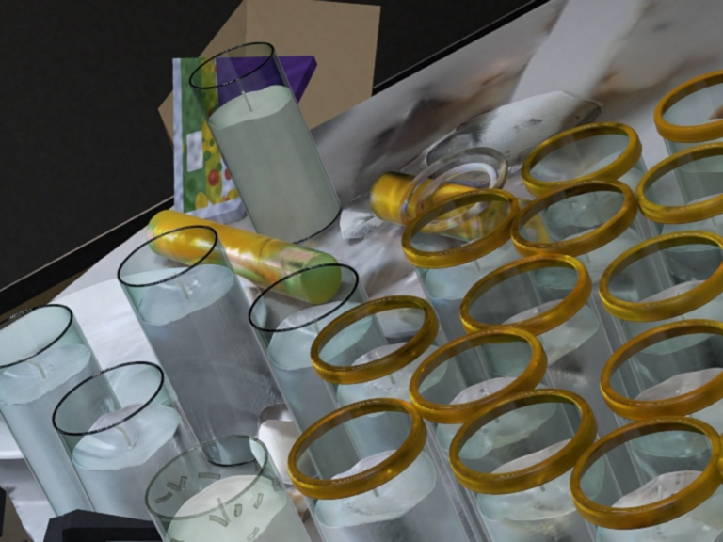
how far is it the translucent ring at pixel [504, 168] to the point at [470, 149] Answer: 5 cm.
What's the distance from my viewpoint to the point at [221, 229]? Answer: 162 cm.
Out of the point at [470, 149] and the point at [609, 233], which one is the farther away? Answer: The point at [470, 149].
Straight-line distance, the point at [660, 131] to the point at [504, 122]? Answer: 39 cm.
Distance from the point at [601, 285] to the point at [221, 229]? Answer: 55 cm.
Estimate the camera's range to the point at [601, 285]. Answer: 112 cm.
What's the distance to the translucent ring at pixel [504, 168] from the camera position? Answer: 148 cm.
Verify: the point at [504, 122] has smaller depth from the camera than the point at [660, 131]. Answer: No.
